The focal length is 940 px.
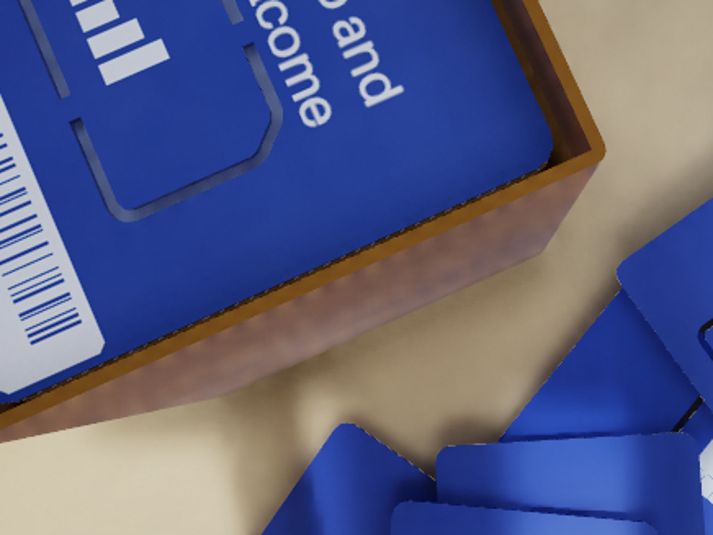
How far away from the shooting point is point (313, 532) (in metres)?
0.159

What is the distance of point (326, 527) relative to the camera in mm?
158

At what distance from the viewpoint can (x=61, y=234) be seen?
88 millimetres

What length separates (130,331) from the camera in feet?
0.285

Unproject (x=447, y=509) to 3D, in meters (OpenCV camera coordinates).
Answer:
(0.015, 0.040, 0.152)

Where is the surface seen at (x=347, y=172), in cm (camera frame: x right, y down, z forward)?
(-0.1, -0.8, 8.5)

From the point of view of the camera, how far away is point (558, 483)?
0.151m

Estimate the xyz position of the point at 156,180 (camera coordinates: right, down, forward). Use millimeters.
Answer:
(-17, -8, 88)

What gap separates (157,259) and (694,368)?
9.7 centimetres

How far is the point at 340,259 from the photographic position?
0.283 feet

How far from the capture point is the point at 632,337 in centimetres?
15.2

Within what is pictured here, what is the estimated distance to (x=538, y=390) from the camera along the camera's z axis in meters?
0.155

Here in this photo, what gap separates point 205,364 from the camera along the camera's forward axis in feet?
0.325
